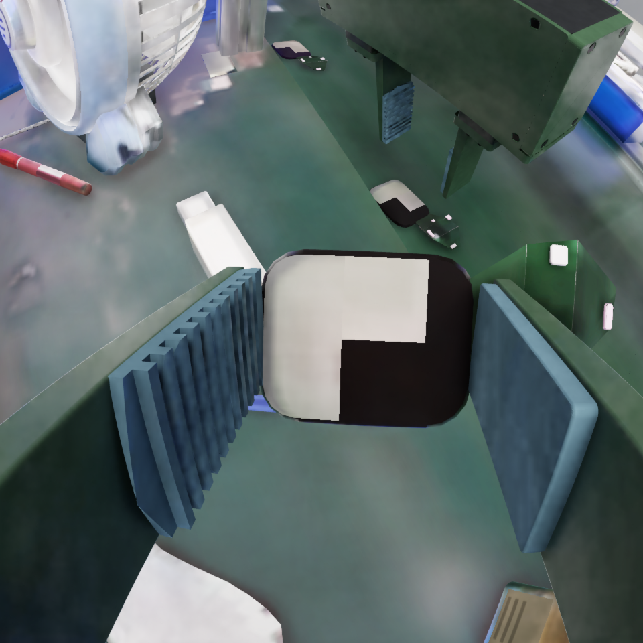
* **in-plane offset from the tool axis to the red pen at 41,171:** left 10.4 inches, then up 2.2 inches
* **gripper advance to level with the red pen at 41,171:** 7.3 inches
